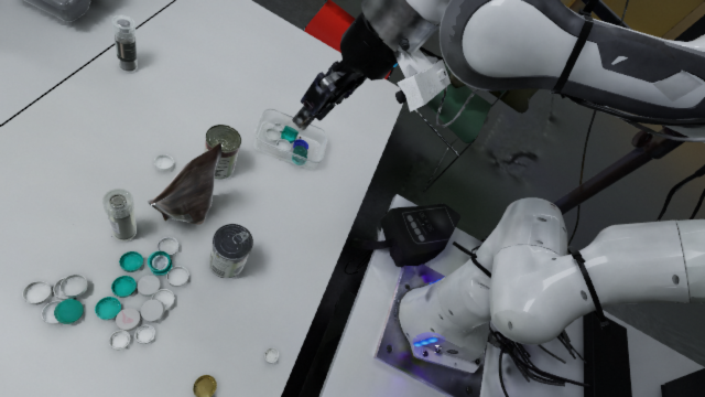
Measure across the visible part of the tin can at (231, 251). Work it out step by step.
Real size ≈ 6.9 cm
Edges: (212, 243), (246, 258)
Size in pixels = √((246 - 212)² + (258 - 243)²) = 37 px
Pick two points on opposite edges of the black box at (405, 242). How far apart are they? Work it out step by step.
Real size ≈ 14.1 cm
Edges: (402, 207), (408, 265)
Size in pixels = √((408 - 402)² + (265 - 207)²) = 58 px
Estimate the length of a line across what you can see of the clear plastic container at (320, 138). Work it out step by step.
Real size ≈ 18.4 cm
Edges: (256, 126), (324, 151)
Size in pixels = √((324 - 256)² + (151 - 126)²) = 72 px
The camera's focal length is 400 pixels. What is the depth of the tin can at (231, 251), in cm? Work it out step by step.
Distance = focal length · real size / size in pixels = 400 · 6.9 / 37 = 74.6 cm
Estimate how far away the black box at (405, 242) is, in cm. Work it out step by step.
Distance = focal length · real size / size in pixels = 400 · 14.1 / 58 = 97.2 cm
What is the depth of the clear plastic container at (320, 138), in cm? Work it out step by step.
Distance = focal length · real size / size in pixels = 400 · 18.4 / 72 = 102.2 cm
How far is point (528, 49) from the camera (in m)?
0.34
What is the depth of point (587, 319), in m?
1.10
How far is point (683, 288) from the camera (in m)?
0.50
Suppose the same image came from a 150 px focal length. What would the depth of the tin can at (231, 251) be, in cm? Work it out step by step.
Distance = focal length · real size / size in pixels = 150 · 6.9 / 37 = 28.0 cm
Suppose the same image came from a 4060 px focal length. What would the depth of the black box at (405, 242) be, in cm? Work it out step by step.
Distance = focal length · real size / size in pixels = 4060 · 14.1 / 58 = 987.0 cm
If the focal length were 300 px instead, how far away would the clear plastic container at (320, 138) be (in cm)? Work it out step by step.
Distance = focal length · real size / size in pixels = 300 · 18.4 / 72 = 76.7 cm
